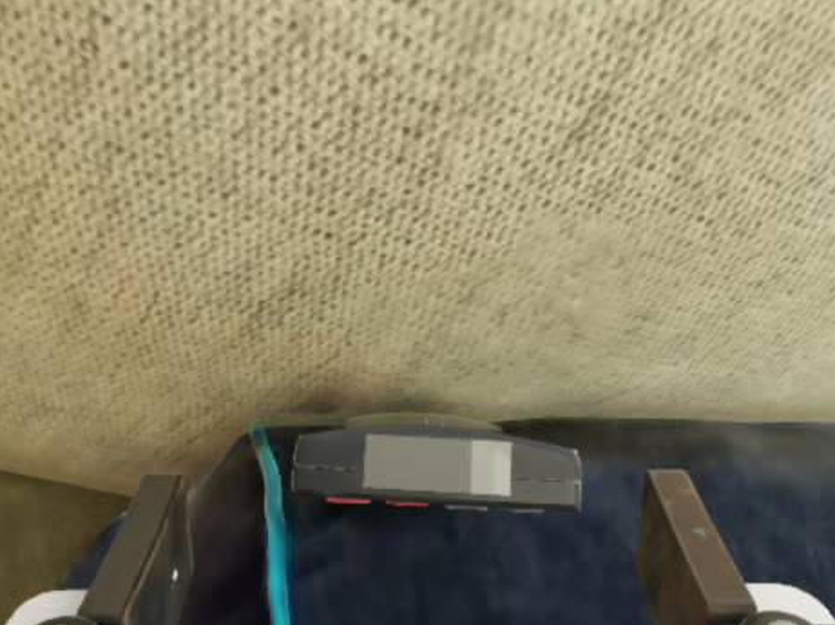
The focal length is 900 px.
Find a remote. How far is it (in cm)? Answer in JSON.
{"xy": [404, 453], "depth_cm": 14.7}
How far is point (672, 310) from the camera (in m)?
0.242
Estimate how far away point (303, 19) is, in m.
0.167
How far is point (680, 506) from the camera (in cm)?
15.4
